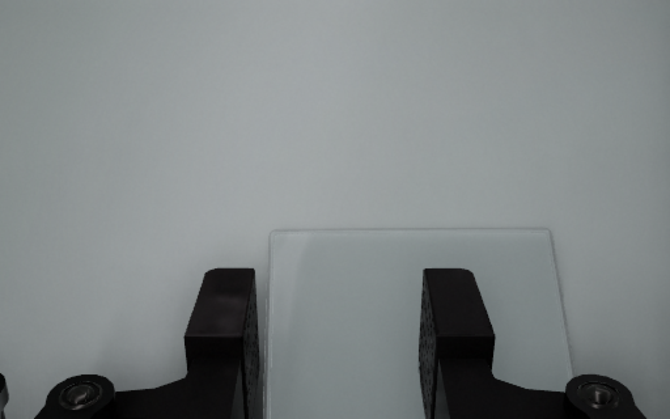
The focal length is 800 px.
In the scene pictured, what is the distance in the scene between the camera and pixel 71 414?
0.295 feet

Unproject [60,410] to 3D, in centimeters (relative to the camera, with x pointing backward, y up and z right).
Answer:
(-9.0, -2.3, -3.1)

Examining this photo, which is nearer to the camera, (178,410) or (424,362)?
(178,410)

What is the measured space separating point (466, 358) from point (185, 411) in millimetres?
36

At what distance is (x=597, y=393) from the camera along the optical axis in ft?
0.302

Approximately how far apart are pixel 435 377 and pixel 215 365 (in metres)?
0.029

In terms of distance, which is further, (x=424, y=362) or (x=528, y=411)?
(x=424, y=362)

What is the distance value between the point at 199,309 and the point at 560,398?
0.157 feet

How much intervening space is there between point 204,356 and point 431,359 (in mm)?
30

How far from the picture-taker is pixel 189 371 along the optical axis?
10.2 centimetres

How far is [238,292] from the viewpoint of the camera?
112 millimetres

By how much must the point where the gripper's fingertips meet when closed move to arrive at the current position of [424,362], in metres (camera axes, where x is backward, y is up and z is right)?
(0.004, -0.005, 0.012)

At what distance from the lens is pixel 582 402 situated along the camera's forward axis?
9.2 cm

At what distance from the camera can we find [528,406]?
9.6cm

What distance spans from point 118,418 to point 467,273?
5.2 cm

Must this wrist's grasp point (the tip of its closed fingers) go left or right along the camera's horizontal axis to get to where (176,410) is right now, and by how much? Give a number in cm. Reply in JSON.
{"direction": "left", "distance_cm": 2.0}

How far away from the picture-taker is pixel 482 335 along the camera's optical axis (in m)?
0.103

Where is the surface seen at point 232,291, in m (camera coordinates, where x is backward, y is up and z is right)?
(-0.112, -0.011, -0.014)

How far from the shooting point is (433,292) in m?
0.112

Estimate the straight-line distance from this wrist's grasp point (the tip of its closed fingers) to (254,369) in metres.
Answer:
0.014

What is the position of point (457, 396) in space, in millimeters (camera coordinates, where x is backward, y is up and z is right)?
(-98, -23, 15)

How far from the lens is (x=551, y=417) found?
9.5cm

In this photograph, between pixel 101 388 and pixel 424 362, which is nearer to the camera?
pixel 101 388
